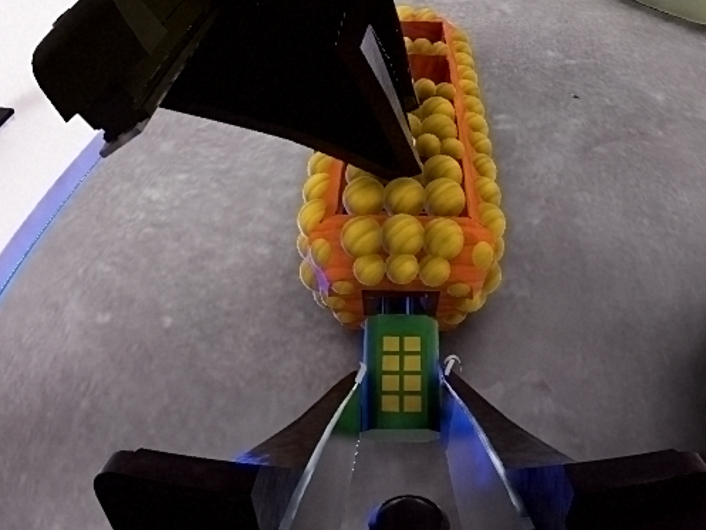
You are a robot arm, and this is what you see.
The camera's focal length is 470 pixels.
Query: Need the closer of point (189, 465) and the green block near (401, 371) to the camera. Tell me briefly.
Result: Out of point (189, 465) and the green block near (401, 371), closest to the camera is point (189, 465).
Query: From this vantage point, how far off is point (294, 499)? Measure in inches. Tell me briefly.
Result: From the viewpoint of this photo, point (294, 499) is 3 inches away.
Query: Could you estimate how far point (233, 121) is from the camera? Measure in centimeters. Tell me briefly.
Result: Relative to the camera, point (233, 121) sits at a depth of 11 centimeters.
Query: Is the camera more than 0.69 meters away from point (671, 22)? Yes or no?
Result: No.
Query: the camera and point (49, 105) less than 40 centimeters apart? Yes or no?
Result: Yes.
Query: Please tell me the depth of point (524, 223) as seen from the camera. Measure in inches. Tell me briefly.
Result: The distance from the camera to point (524, 223) is 8 inches.
